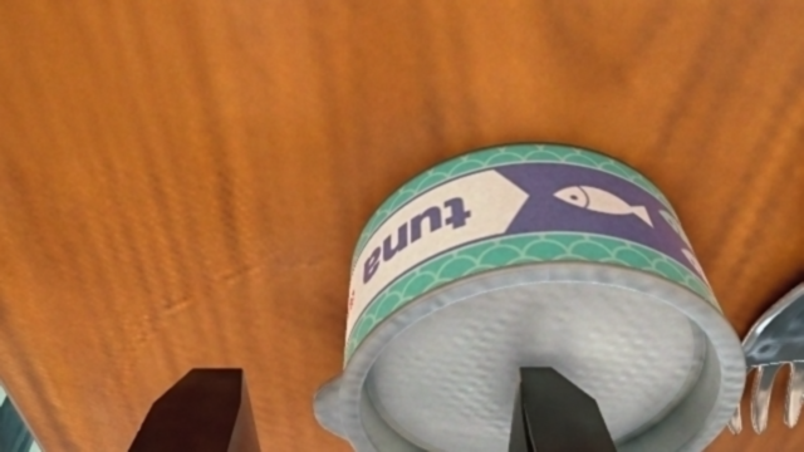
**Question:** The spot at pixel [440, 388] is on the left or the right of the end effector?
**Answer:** From what I can see, right.

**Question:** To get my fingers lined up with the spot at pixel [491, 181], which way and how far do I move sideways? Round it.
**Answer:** Close to 2 cm to the right.

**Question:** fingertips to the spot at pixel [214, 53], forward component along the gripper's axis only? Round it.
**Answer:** Looks like 3 cm.

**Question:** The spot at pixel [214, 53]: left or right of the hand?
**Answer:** Left.

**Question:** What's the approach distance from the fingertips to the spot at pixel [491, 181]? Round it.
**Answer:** 2 cm in the pointing direction.

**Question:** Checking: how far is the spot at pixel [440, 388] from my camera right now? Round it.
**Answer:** 12 cm.

